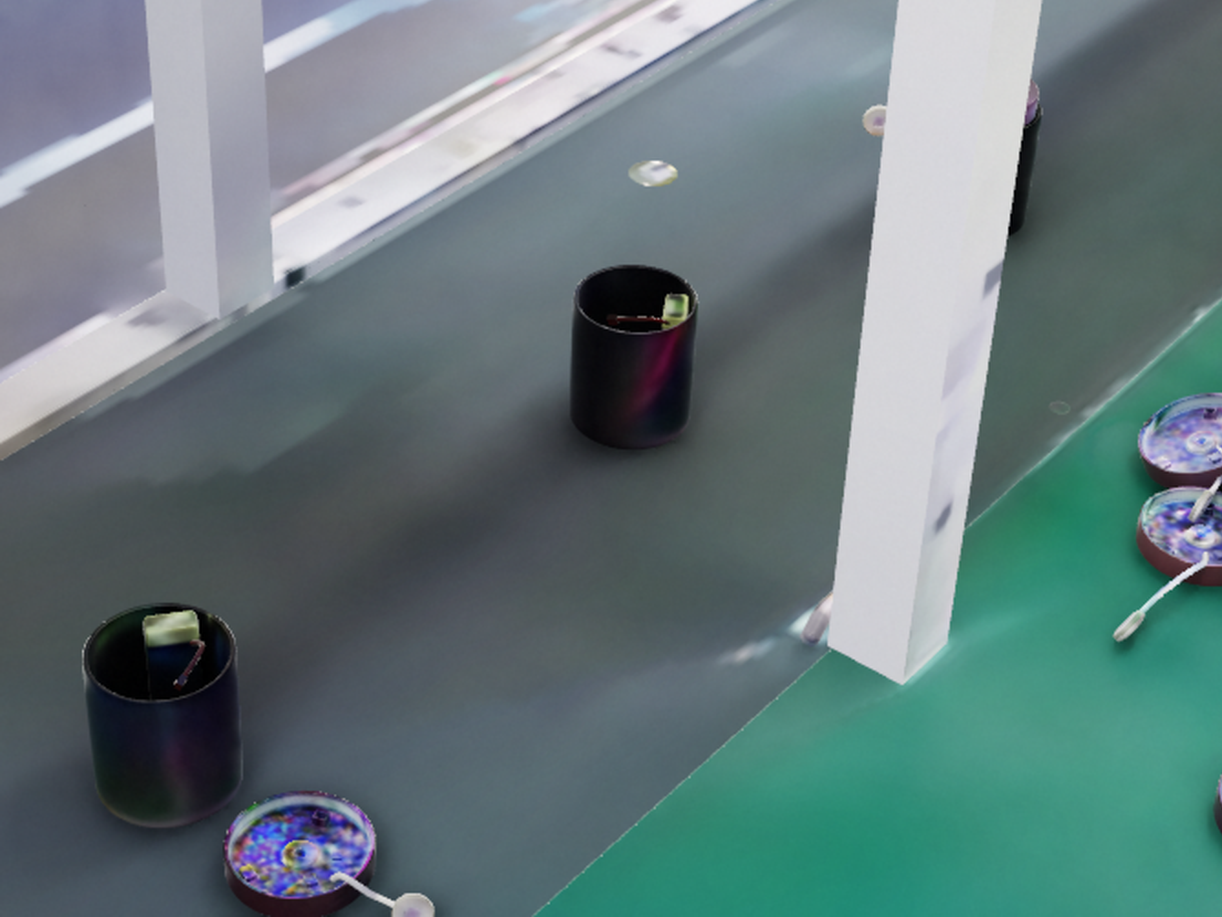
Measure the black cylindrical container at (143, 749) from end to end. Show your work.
Actual size ≈ 9.2 cm
Edge pixels: (155, 603), (171, 827)
Size in pixels = √((171 − 155)² + (827 − 603)²) = 225 px
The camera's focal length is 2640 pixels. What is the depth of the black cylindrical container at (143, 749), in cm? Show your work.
Depth = focal length × actual size ÷ size in pixels = 2640 × 9.2 ÷ 225 = 107.9 cm
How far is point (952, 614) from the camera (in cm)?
121.6
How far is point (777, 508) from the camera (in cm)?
128.6
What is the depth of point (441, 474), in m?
1.293
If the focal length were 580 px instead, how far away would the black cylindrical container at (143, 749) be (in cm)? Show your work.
Depth = focal length × actual size ÷ size in pixels = 580 × 9.2 ÷ 225 = 23.7 cm
